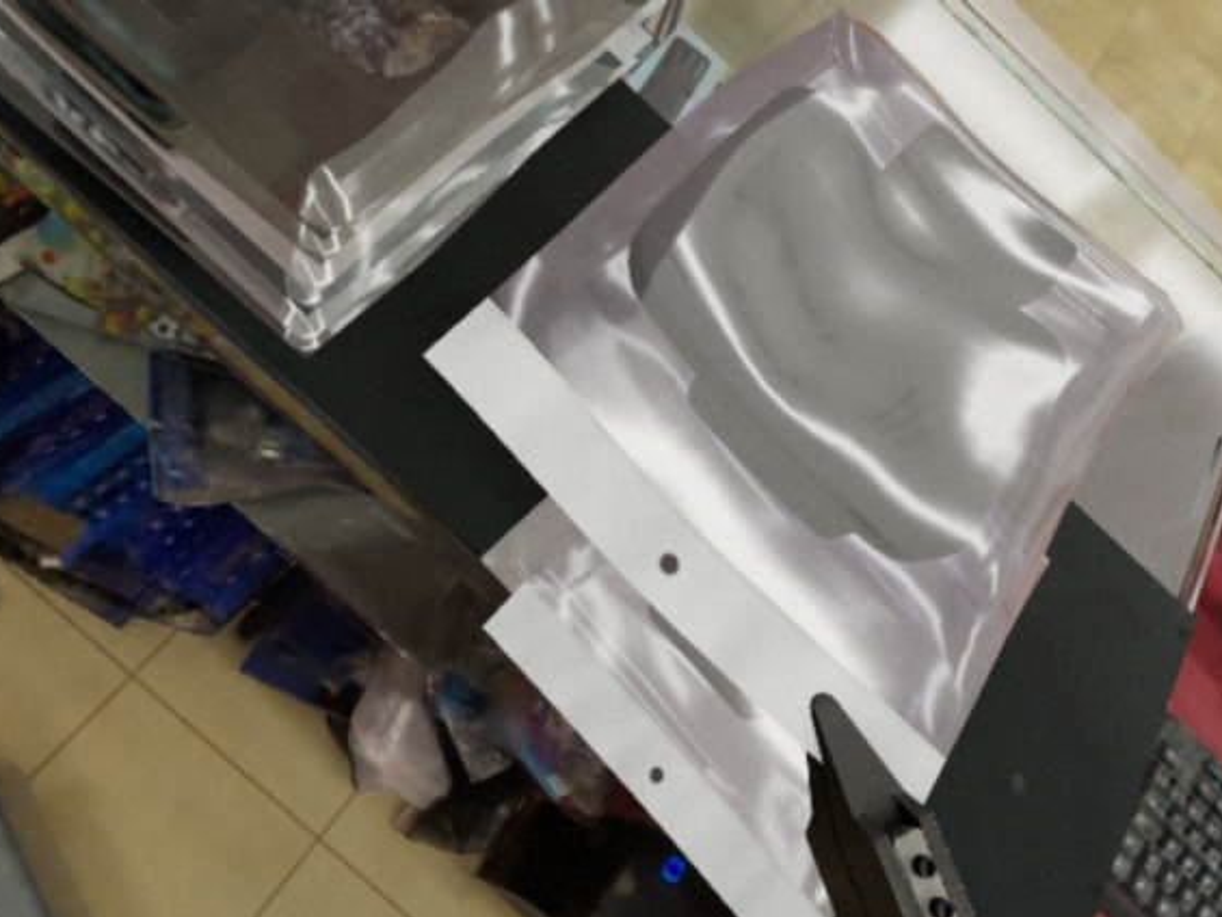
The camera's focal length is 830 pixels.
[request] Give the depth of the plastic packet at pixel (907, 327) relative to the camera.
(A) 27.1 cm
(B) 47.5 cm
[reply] (A) 27.1 cm
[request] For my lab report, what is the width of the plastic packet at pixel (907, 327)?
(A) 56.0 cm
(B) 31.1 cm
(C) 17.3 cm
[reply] (C) 17.3 cm
